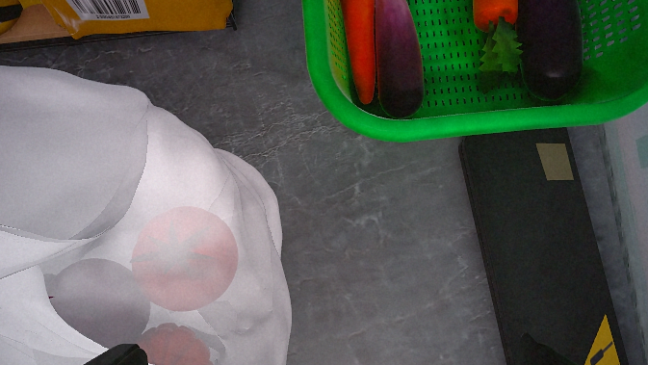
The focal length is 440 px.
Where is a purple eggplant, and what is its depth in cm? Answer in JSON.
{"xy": [390, 51], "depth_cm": 36.7}
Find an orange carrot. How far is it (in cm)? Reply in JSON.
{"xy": [354, 35], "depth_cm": 38.1}
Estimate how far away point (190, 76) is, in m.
0.403
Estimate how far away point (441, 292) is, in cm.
38.0
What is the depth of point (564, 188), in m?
0.372
